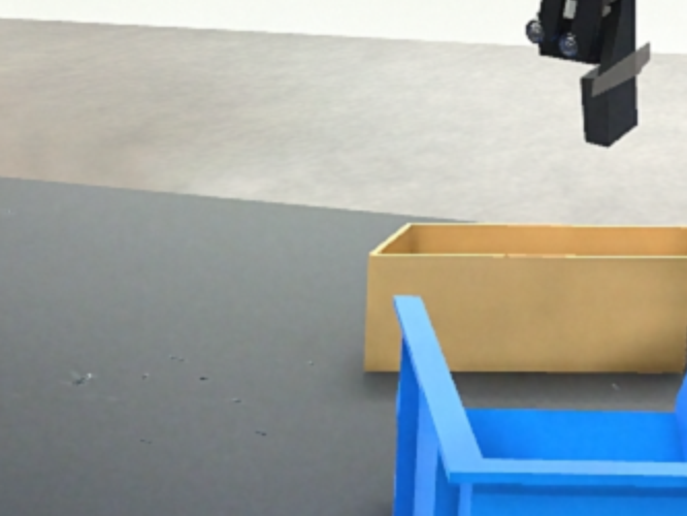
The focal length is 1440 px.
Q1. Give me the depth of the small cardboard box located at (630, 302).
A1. approx. 62.9 centimetres

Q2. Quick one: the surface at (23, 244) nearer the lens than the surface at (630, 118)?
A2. no

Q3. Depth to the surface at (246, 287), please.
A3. approx. 74.9 centimetres

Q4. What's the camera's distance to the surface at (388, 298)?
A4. approx. 61.8 centimetres

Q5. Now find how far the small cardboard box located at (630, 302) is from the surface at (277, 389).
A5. approx. 15.8 centimetres

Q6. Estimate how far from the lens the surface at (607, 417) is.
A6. approx. 50.5 centimetres

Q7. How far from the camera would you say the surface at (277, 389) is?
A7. approx. 60.0 centimetres

